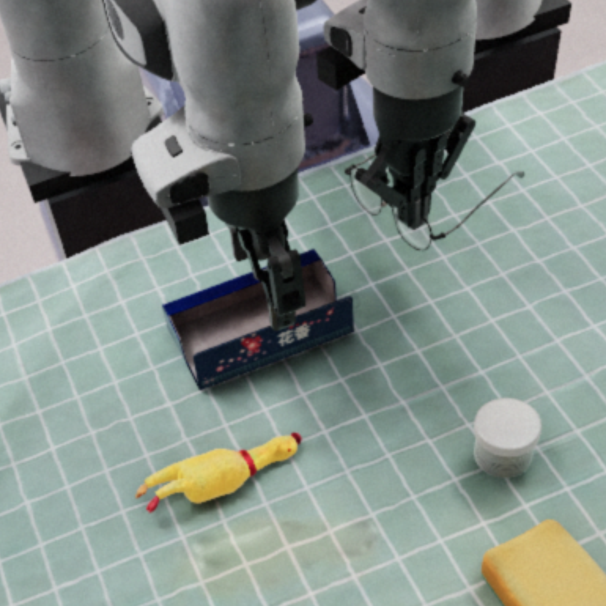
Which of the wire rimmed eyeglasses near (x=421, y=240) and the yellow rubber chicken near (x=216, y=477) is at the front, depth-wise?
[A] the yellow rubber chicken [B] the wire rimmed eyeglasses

A

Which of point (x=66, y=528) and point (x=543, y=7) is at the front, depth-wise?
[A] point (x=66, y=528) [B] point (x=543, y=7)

A

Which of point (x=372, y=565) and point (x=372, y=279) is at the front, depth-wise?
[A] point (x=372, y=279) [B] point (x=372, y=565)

B

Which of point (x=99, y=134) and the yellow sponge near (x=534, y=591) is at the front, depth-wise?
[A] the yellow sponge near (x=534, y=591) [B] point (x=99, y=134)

A

